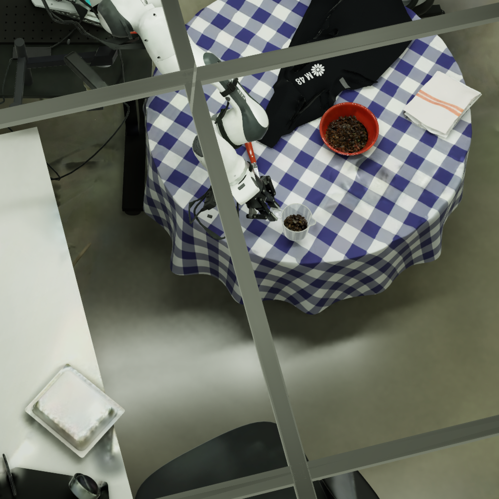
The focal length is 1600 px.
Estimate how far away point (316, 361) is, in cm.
499.1
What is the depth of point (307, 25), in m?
4.603
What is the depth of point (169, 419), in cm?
490.8
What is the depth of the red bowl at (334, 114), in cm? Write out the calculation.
Real size ≈ 16.5 cm
Edges: (319, 128), (379, 128)
Size in the image = 379 − 319 = 60 px
Depth = focal length × real size ÷ size in the image = 1600 × 16.5 ÷ 60 = 440.0 cm
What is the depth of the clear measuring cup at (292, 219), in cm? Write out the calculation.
Real size ≈ 8.5 cm
Edges: (282, 226), (309, 209)
Size in the image = √((309 − 282)² + (226 − 209)²) = 32 px
Depth = focal length × real size ÷ size in the image = 1600 × 8.5 ÷ 32 = 425.0 cm
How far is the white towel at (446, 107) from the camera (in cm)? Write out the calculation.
Real size ≈ 14.5 cm
Edges: (421, 87), (460, 119)
Size in the image = √((460 − 421)² + (119 − 87)²) = 50 px
Depth = focal length × real size ÷ size in the image = 1600 × 14.5 ÷ 50 = 464.0 cm
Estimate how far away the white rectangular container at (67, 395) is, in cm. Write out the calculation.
Real size ≈ 20.0 cm
Edges: (45, 386), (103, 434)
Size in the image = √((103 − 45)² + (434 − 386)²) = 75 px
Depth = focal length × real size ÷ size in the image = 1600 × 20.0 ÷ 75 = 426.7 cm
